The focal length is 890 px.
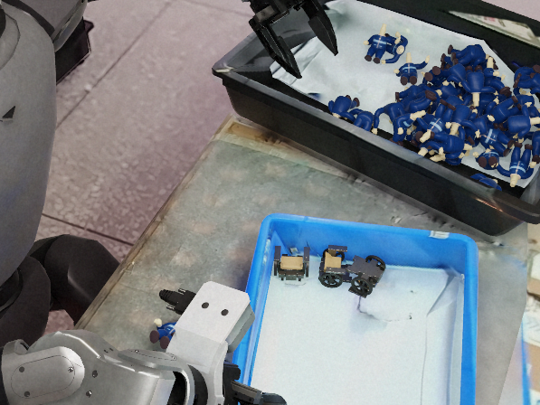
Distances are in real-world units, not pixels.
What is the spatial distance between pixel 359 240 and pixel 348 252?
2.3 cm

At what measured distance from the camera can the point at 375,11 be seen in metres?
1.340

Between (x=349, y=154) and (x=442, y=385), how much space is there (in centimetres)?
32.8

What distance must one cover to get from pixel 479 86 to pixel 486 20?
0.120 meters

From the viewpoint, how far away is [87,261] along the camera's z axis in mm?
1149

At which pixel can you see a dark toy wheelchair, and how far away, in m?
(370,274), 1.001 m

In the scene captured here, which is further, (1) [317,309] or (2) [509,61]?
(2) [509,61]

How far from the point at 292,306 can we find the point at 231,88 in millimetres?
299

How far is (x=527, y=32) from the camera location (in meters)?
1.208

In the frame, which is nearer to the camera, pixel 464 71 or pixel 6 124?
pixel 6 124

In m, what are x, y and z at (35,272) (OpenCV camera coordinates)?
(-0.278, 0.083, 1.067)

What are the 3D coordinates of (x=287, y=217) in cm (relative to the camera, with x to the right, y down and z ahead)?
(2.0, 1.7, 102.3)

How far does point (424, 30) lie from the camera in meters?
1.308

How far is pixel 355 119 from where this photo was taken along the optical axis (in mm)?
1193

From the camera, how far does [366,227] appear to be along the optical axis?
1.016 m

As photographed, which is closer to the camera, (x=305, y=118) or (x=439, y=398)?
(x=439, y=398)

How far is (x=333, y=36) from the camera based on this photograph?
41.07 inches

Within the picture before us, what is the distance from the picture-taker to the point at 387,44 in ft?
4.337
